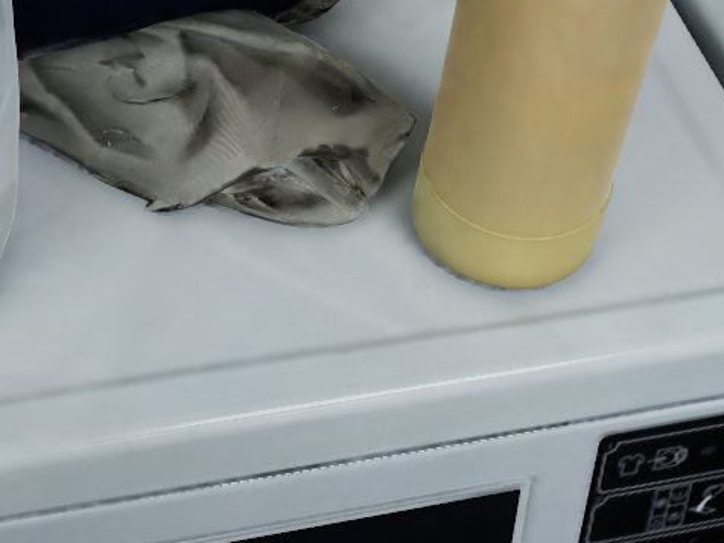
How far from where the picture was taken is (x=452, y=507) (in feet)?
3.077

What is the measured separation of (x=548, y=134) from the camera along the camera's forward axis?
853mm

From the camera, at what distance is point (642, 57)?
840 millimetres

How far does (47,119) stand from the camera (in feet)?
3.121

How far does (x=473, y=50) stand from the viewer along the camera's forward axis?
843 millimetres

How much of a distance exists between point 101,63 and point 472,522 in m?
0.290

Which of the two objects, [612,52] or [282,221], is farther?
[282,221]

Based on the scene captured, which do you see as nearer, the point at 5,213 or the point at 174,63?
the point at 5,213

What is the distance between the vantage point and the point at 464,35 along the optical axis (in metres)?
0.847

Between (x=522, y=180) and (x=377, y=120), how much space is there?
0.350 ft

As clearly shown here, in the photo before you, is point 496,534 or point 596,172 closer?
point 596,172

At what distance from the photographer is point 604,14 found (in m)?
0.801

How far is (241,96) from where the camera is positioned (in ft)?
3.094

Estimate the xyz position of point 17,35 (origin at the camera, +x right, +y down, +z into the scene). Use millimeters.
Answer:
(-171, -117, 952)

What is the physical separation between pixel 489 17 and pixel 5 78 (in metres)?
0.209

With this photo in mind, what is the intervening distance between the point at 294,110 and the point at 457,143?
10.1 centimetres

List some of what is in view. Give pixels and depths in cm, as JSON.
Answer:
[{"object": "grey beige cloth", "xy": [207, 131], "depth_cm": 94.0}, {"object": "yellow water bottle", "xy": [581, 66], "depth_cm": 82.2}]

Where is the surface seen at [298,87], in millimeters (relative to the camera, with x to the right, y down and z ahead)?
(-31, -90, 945)
